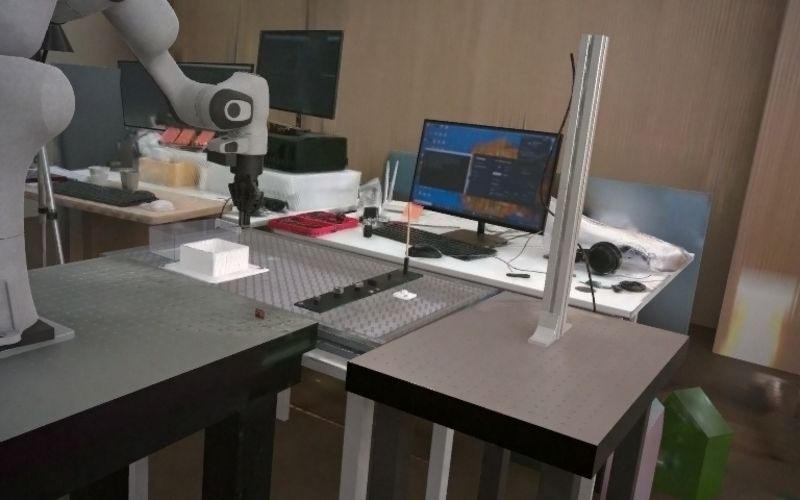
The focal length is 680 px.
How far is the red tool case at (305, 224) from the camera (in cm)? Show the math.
True size ≈ 33.2 cm
Edges: (267, 224), (358, 224)
Apparent size = 358 − 267 = 91 px
Distance = focal length × true size ÷ apparent size = 680 × 33.2 ÷ 91 = 248.1 cm
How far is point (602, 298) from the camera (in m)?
1.828
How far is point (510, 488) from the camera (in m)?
2.177
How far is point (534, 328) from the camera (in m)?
1.361
